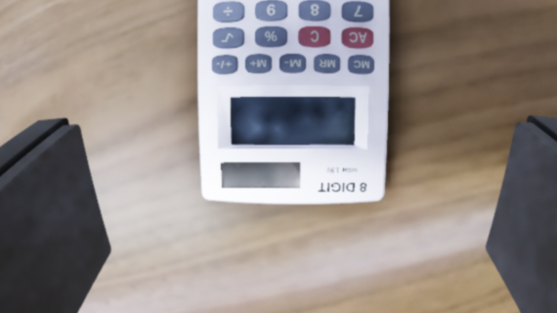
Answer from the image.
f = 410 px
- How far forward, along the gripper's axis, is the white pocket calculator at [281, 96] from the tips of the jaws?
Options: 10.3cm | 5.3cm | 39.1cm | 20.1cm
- 5.3cm
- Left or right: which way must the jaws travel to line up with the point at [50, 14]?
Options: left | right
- left
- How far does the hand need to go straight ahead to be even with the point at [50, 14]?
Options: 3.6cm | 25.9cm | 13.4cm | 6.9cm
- 6.9cm
